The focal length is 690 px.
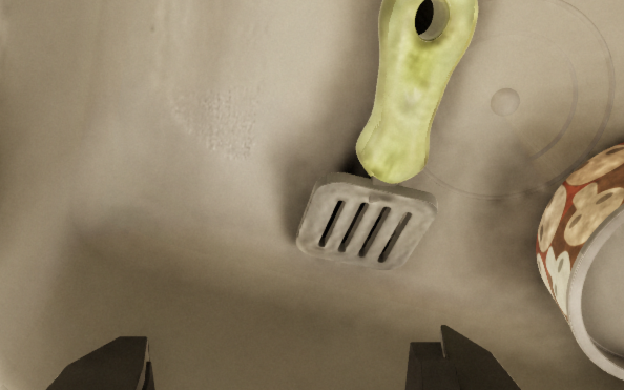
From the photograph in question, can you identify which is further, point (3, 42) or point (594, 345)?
point (594, 345)

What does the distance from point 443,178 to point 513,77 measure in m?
0.034

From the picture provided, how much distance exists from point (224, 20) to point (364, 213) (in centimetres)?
6.4

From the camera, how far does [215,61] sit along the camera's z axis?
187 millimetres

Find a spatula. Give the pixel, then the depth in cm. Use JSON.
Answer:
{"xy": [398, 155], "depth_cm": 17.7}

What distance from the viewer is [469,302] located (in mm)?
216

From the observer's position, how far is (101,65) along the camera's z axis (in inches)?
6.88

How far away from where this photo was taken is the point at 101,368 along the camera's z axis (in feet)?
0.306

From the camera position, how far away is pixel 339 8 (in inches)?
7.15

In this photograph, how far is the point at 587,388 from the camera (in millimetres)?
210

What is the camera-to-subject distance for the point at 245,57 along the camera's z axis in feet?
0.613

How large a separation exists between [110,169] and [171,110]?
2.4 cm

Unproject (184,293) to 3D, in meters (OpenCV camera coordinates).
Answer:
(-0.036, 0.028, 0.194)

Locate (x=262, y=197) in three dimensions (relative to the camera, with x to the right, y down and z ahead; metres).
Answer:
(-0.015, 0.001, 0.204)

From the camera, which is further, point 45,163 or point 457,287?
point 457,287

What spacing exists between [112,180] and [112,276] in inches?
1.10

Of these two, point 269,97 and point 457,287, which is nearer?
point 269,97

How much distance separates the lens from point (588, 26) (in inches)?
7.23
